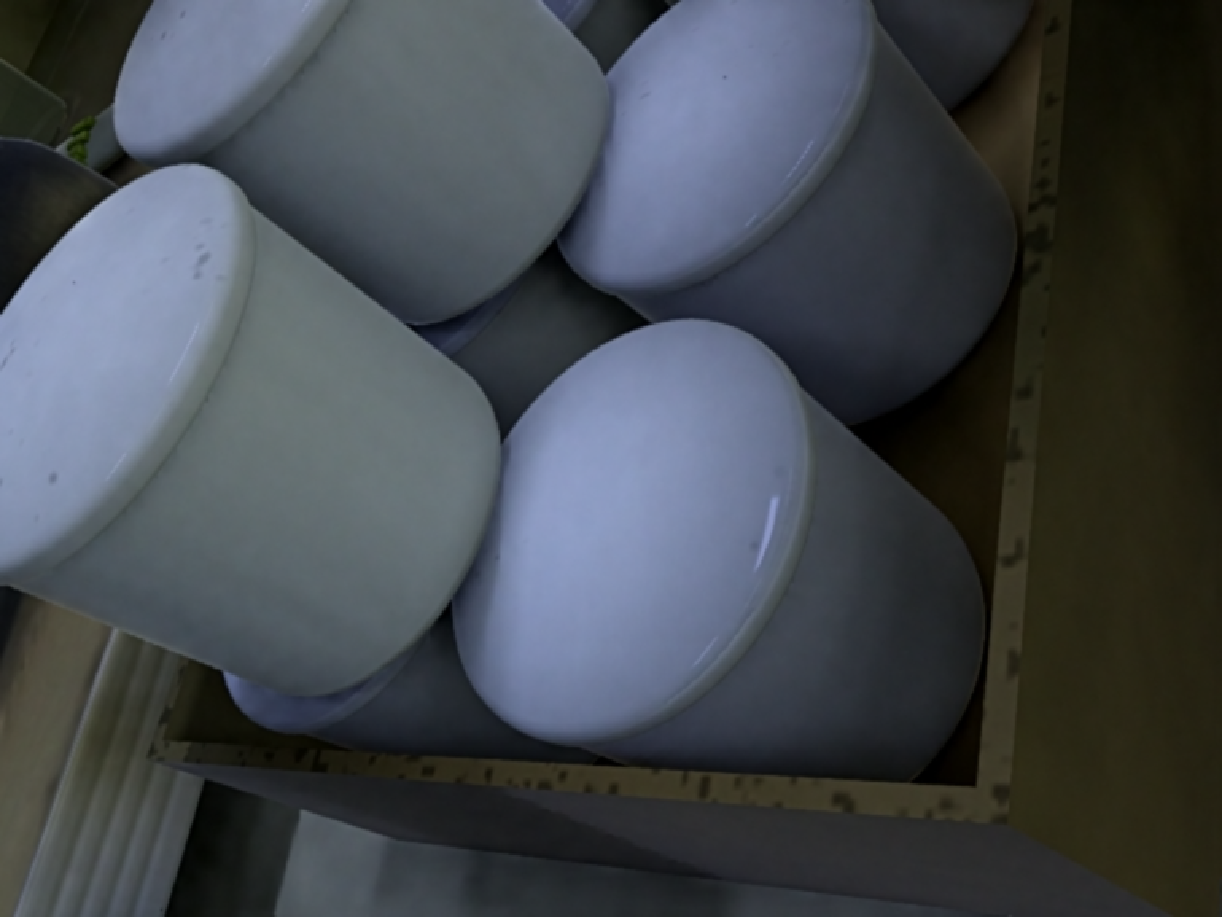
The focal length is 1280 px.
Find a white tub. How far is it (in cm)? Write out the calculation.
Position in the image: (284, 550)
Edge pixels: (189, 657), (401, 323)
Span in the image = sqrt((401 - 189)**2 + (657 - 323)**2) = 396 px
Real span ~ 8.1 cm
Distance from the camera = focal length * real span / span in the image = 1280 * 8.1 / 396 = 26.2 cm
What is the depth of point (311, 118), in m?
0.265
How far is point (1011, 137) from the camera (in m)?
0.345
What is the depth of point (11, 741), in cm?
40.4
